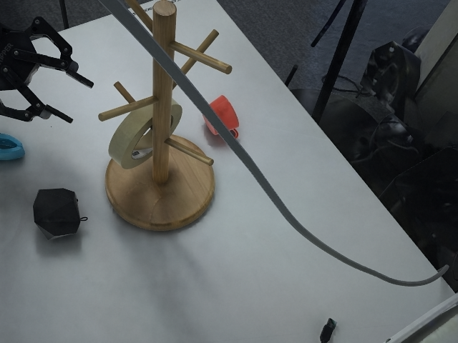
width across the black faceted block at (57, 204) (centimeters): 5.8
